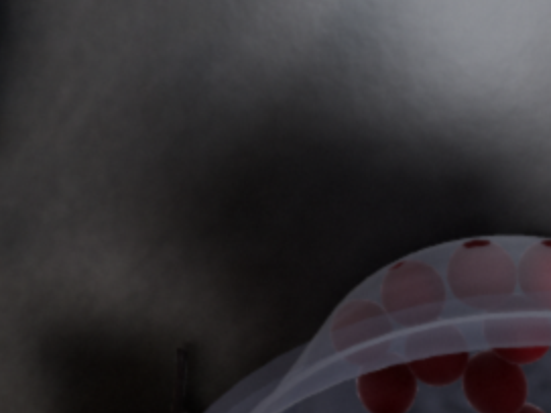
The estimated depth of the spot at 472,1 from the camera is 7.7 cm.
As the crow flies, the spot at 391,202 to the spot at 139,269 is 6.4 cm.
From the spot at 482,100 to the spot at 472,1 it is 1.8 cm.
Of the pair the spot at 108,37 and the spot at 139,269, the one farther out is the spot at 139,269.
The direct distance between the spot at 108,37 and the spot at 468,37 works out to 7.4 cm.
